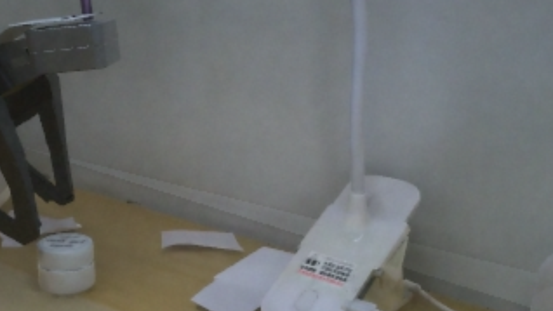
how far point [7, 77] from the white desk lamp seen at [353, 238]
Answer in inches. Roughly is fine. 8
camera to the white paper rectangle seen at [216, 238] distance pls
Answer in inches. Roughly is fine. 20
How far into the scene is the white desk lamp seen at [353, 238], counting from the camera, in inches? Roughly is fine. 16
How far from the camera would you say the white gel pot seen at [68, 258] is, in inches? Roughly is fine. 16
